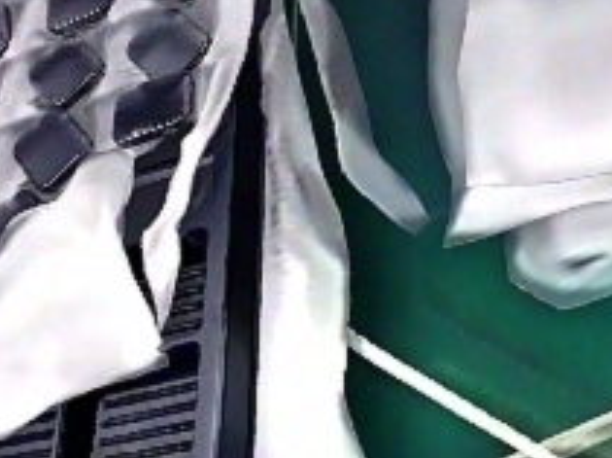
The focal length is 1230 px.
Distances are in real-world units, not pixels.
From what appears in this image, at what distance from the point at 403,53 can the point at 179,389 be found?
0.228 metres

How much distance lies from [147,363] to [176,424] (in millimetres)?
29

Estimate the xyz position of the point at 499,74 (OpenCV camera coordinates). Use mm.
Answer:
(86, -69, 564)

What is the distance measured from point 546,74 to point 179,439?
225 millimetres

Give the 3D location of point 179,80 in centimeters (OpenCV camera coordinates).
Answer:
(-6.4, -7.6, 62.3)

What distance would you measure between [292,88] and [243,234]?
9.1 cm

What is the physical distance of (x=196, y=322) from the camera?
555 millimetres

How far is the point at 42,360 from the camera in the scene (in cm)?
53.9

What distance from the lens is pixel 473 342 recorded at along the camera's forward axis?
554 mm

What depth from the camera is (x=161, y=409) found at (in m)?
0.537

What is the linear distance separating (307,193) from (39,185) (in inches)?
5.77

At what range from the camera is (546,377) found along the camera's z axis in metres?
0.531

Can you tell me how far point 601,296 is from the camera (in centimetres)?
52.3

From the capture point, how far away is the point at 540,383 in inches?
20.91

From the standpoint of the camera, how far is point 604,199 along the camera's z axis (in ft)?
1.722

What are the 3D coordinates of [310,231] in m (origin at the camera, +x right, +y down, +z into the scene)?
(0.002, 0.001, 0.574)

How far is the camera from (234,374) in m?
0.518
